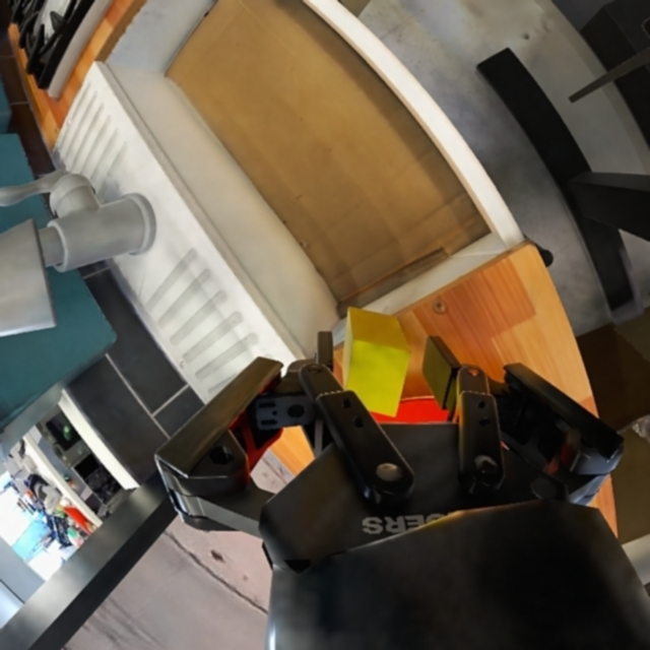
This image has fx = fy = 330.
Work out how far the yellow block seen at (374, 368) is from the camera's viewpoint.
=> Around 6 in.
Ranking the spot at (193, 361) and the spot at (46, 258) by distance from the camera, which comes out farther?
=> The spot at (193, 361).
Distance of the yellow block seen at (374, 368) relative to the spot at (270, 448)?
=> Around 6 in.
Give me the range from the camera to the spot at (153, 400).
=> Around 10 in.
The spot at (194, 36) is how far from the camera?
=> Around 9 in.
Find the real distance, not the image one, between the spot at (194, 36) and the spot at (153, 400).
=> Around 14 in.
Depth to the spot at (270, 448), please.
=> Around 11 in.
